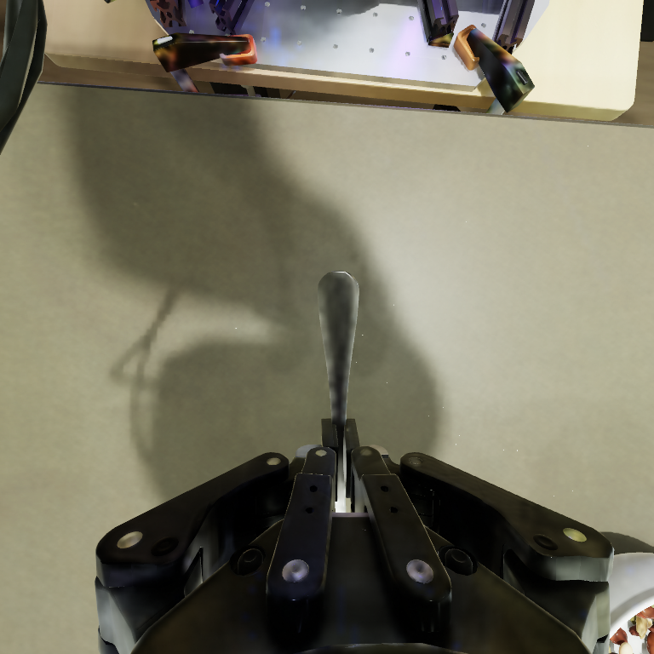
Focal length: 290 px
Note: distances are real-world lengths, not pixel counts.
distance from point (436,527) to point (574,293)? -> 9.8 inches
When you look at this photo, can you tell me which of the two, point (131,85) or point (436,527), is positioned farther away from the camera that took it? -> point (131,85)
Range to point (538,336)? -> 9.9 inches
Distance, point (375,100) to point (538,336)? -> 52.6 inches
